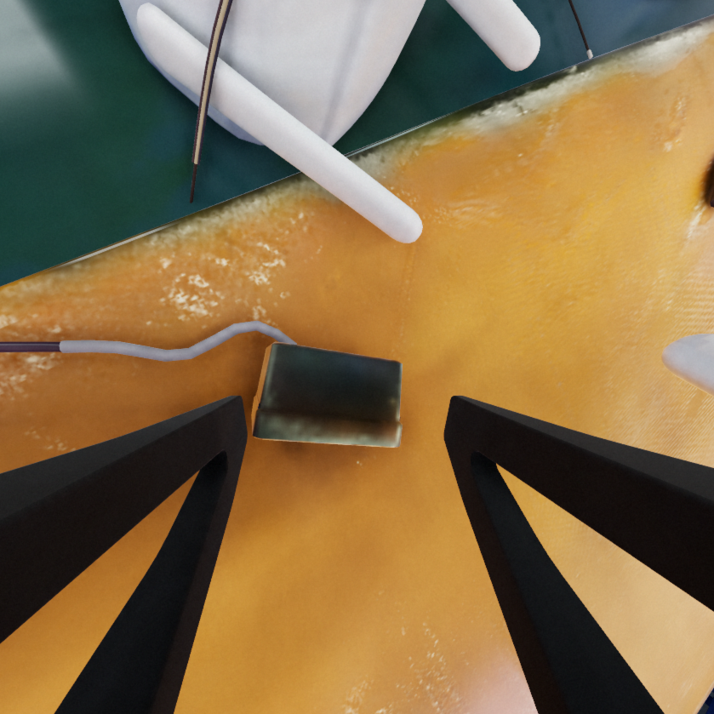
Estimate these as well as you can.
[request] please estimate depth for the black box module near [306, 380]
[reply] 9.2 cm.
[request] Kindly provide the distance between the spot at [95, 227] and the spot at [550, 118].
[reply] 26.3 cm.
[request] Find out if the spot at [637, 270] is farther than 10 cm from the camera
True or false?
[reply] True.
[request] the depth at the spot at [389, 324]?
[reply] 14.7 cm.
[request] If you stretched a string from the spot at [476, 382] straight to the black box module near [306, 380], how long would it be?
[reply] 11.2 cm.
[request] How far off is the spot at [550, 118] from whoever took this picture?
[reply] 19.0 cm.
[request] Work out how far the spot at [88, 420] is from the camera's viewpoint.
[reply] 9.9 cm.
